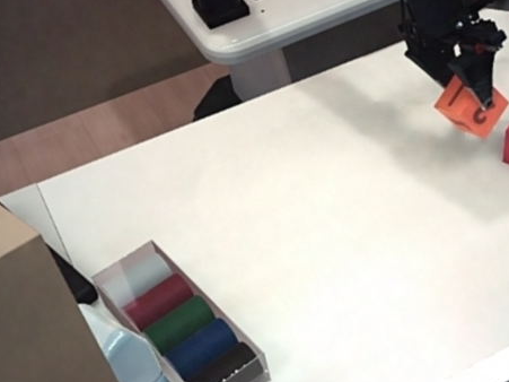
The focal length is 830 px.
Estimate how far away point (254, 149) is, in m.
1.049
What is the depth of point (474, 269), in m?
0.896
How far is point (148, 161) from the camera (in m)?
1.049
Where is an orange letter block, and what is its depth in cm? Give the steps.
Pixel: (457, 107)
Opposite edges: (445, 87), (497, 121)
Size in the image = √((497 − 445)² + (121 − 87)²) = 62 px
Real size ≈ 7.0 cm
Depth = focal length × real size / size in the image = 830 × 7.0 / 62 = 93.7 cm
